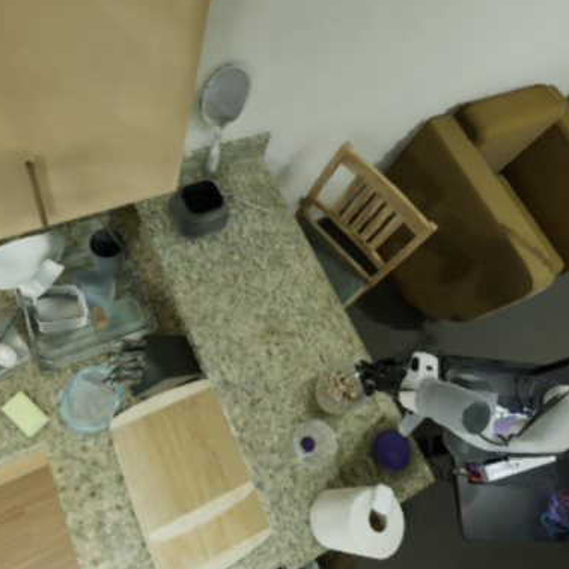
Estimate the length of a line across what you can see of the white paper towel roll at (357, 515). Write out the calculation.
Real span ~ 15.3 cm
Endpoints: (350, 553), (364, 486)
Apparent span = sqrt((364 - 350)**2 + (553 - 486)**2) = 68 px
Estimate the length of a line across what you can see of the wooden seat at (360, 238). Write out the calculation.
Real span ~ 44.9 cm
Endpoints: (311, 188), (391, 269)
Apparent span = sqrt((391 - 311)**2 + (269 - 188)**2) = 114 px
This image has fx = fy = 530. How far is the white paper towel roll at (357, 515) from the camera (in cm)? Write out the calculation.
Distance from the camera = focal length * real span / apparent span = 530 * 15.3 / 68 = 119.2 cm
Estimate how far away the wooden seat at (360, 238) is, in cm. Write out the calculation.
Distance from the camera = focal length * real span / apparent span = 530 * 44.9 / 114 = 208.7 cm
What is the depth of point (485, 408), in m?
1.07
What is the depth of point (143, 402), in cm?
152.7
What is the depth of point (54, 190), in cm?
100.4
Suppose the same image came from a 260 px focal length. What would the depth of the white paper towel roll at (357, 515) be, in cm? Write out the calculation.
Distance from the camera = focal length * real span / apparent span = 260 * 15.3 / 68 = 58.5 cm
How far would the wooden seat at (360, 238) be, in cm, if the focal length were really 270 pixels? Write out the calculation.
Distance from the camera = focal length * real span / apparent span = 270 * 44.9 / 114 = 106.3 cm
